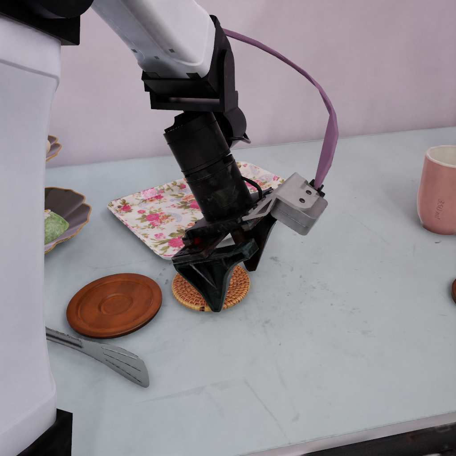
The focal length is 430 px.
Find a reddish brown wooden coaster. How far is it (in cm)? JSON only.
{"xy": [129, 299], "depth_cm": 53.3}
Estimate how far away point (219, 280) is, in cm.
47.3
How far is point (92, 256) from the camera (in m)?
0.625
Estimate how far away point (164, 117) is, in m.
0.917
